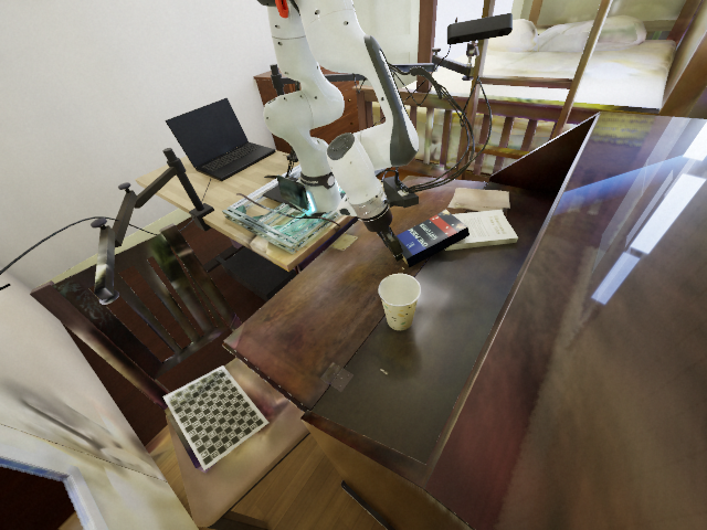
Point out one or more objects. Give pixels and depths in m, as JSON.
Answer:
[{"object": "coffee cup", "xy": [398, 311], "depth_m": 0.602}, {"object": "chair", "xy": [94, 331], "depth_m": 0.776}, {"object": "beige folded paper", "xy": [461, 198], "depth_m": 0.996}, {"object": "laptop", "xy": [213, 133], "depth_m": 1.576}, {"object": "checkered board", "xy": [213, 395], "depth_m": 0.935}, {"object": "white book", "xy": [497, 224], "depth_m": 0.857}]

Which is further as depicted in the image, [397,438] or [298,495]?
[298,495]

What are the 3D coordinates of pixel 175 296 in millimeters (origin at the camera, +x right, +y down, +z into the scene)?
(-1215, 214, 1992)

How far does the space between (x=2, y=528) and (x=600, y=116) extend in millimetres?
1493

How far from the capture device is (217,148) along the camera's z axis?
1.604m

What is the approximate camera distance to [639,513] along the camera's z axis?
23.2cm

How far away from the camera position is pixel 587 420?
282 millimetres

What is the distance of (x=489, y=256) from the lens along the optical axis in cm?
80.0

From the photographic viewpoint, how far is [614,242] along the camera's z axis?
442mm

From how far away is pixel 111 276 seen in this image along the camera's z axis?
2.019 ft

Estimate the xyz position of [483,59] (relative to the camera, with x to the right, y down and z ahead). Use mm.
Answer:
(546, -867, 1231)

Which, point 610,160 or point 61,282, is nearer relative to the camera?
point 610,160

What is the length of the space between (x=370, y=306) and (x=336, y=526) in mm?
909

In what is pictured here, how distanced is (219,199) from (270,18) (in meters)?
0.790

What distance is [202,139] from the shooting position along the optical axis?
5.062 feet

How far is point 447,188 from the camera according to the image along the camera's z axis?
3.605ft

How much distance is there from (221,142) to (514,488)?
6.014 ft

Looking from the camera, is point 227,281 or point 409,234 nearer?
point 409,234
